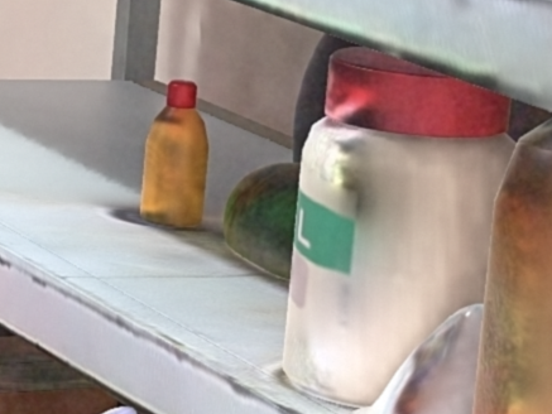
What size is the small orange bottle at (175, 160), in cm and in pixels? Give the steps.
Real size ≈ 12.0 cm
Endpoints: (170, 226), (180, 108)
Apparent size = √((180 − 170)² + (226 − 108)²) = 118 px
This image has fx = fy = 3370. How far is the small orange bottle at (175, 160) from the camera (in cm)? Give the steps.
Depth = focal length × real size / apparent size = 3370 × 12.0 / 118 = 342.7 cm
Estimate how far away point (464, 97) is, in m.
2.701
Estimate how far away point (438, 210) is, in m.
2.698
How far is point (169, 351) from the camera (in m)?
2.923
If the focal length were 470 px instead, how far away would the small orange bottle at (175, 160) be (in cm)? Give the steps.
Depth = focal length × real size / apparent size = 470 × 12.0 / 118 = 47.8 cm
